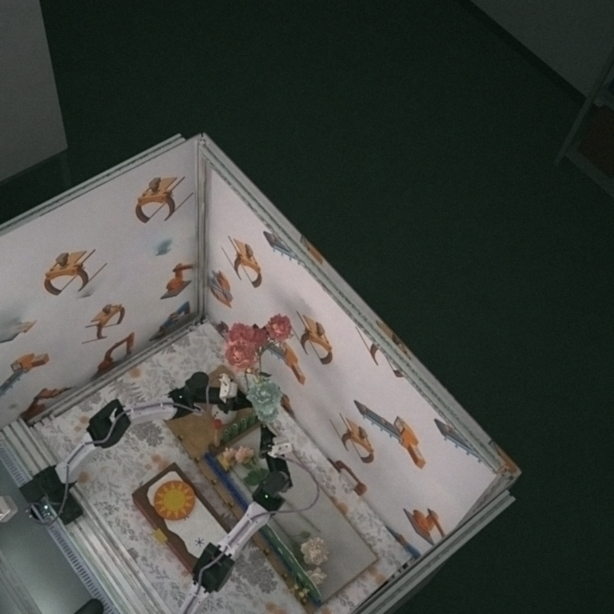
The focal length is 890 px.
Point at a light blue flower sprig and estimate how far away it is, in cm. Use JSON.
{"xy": [267, 412], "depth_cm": 247.6}
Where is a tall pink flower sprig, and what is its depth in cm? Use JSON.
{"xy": [242, 355], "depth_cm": 243.3}
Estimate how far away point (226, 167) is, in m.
2.441
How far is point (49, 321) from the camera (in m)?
2.686
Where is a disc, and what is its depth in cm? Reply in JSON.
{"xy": [171, 496], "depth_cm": 280.3}
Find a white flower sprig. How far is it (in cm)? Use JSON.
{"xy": [308, 554], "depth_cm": 276.8}
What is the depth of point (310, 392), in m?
2.880
